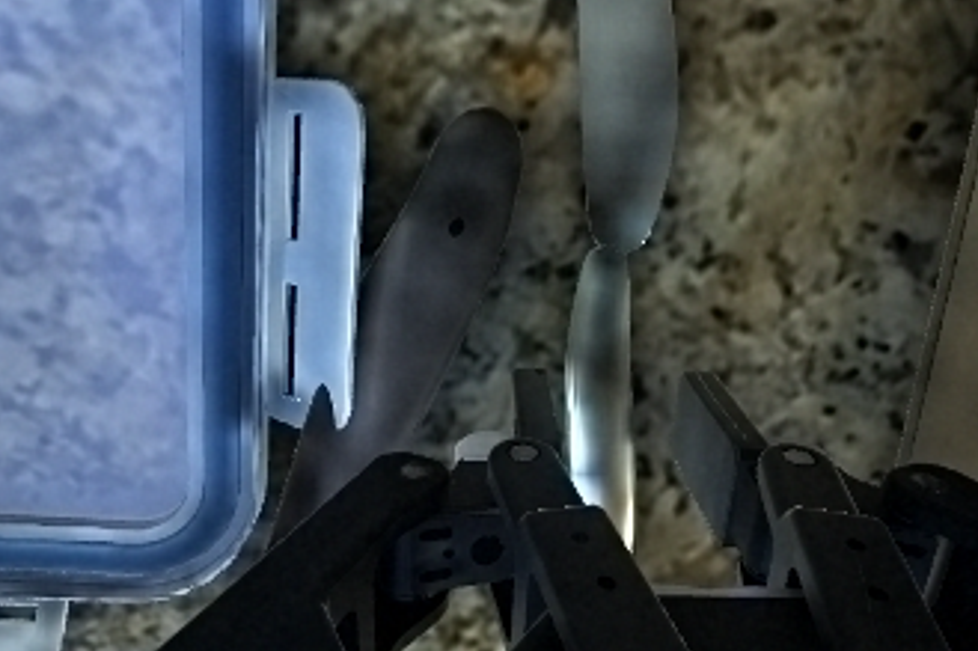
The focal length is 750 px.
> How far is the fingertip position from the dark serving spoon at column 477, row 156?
The fingertips are 6.3 centimetres from the dark serving spoon at column 477, row 156.
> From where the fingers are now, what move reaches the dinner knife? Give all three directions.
Head 0.1 centimetres right, 7.6 centimetres up and 2.3 centimetres forward.
